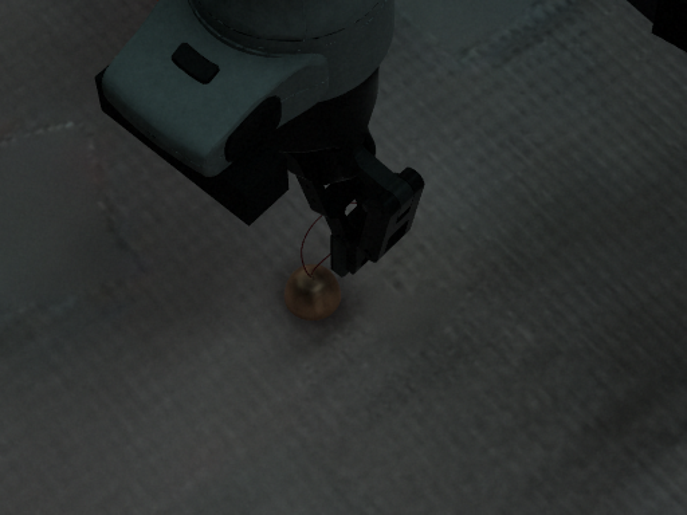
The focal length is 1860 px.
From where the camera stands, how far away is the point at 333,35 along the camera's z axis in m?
0.753

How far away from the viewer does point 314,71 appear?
0.763m

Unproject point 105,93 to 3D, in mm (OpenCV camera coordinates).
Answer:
(-100, -69, 779)

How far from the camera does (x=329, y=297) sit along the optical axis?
99.7cm

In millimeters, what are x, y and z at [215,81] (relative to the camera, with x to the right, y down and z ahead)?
(-52, -72, 760)

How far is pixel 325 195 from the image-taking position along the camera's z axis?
0.878 meters

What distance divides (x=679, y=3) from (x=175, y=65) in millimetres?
216

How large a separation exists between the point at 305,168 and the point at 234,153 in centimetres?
10.1

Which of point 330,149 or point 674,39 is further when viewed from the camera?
point 330,149

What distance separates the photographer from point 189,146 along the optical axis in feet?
2.480

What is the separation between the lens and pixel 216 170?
766 mm

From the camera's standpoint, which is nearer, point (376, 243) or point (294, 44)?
point (294, 44)

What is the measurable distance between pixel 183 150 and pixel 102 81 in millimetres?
49

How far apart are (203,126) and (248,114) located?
1.9cm

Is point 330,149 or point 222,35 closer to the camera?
point 222,35

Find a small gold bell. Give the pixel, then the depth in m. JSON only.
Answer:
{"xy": [307, 291], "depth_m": 0.993}

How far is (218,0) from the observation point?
0.747 metres

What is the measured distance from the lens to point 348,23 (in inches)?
29.58
